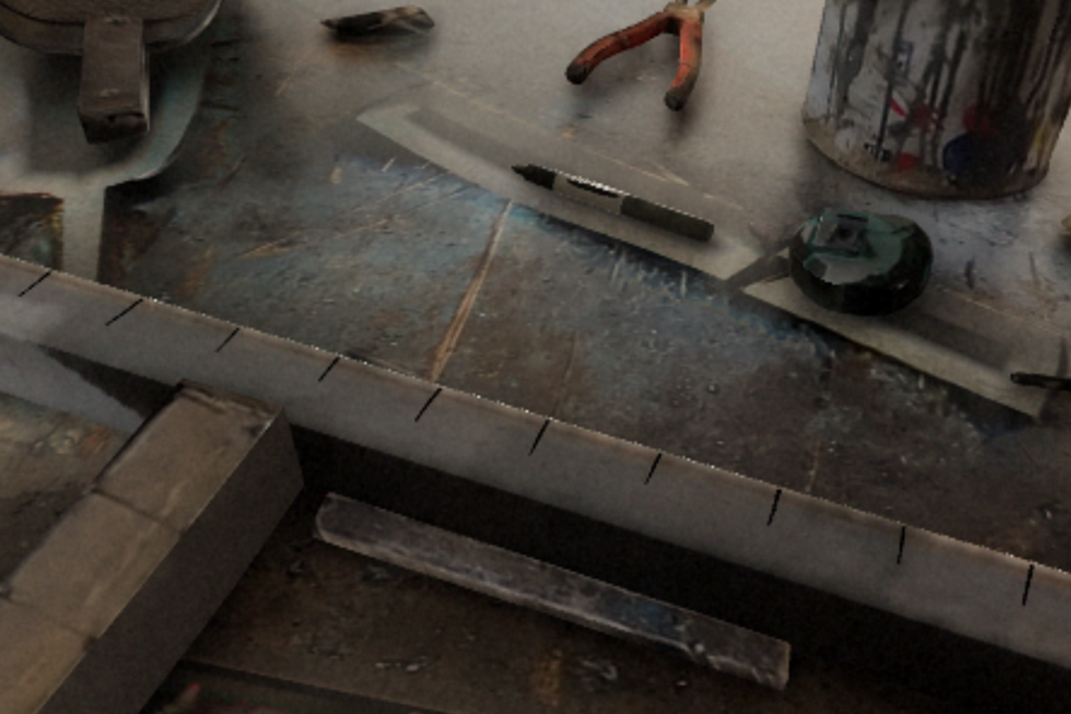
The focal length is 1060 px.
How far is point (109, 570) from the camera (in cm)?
38.7
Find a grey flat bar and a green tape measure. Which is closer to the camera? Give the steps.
Grey flat bar: pixel (580, 604), depth ≈ 44.5 cm
Green tape measure: pixel (840, 256), depth ≈ 59.4 cm
Depths: 44.5 < 59.4
Closer to the camera: grey flat bar
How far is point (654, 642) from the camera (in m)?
0.436
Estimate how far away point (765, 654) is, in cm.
43.3
